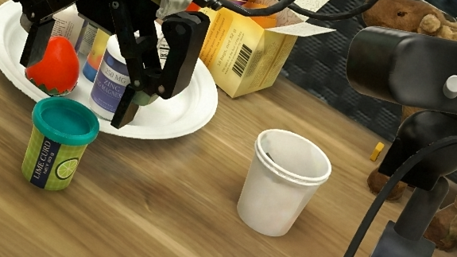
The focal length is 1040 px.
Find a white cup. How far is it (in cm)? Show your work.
Pixel: (275, 212)
Edge pixels: (255, 231), (302, 137)
Size in pixels = sqrt((302 - 255)^2 + (231 - 137)^2) = 105 px
Physical size: about 8.4 cm
Distance from the camera = focal length * physical size / size in pixels = 1040 * 8.4 / 105 = 83.2 cm
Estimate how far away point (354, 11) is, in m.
0.628
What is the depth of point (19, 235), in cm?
72.0
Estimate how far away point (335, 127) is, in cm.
100.4
